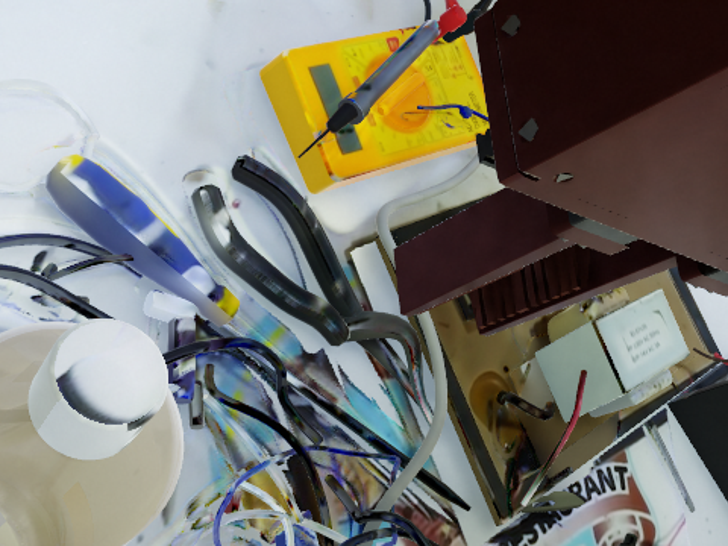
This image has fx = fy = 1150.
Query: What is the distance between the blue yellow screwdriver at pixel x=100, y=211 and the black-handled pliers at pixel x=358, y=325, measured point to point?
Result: 13.8 centimeters.
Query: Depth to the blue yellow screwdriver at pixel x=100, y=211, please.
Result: 48.6 centimeters.
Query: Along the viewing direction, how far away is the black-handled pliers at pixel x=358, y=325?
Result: 55.5 centimeters.
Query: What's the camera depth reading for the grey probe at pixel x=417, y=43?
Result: 60.0 centimeters.
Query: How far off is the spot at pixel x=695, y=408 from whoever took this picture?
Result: 66.8 centimeters.
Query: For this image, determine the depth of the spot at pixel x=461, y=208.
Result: 62.0 centimeters.
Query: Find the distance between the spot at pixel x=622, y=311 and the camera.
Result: 58.9 centimeters.
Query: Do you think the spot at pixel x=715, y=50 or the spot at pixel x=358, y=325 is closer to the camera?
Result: The spot at pixel x=715, y=50.
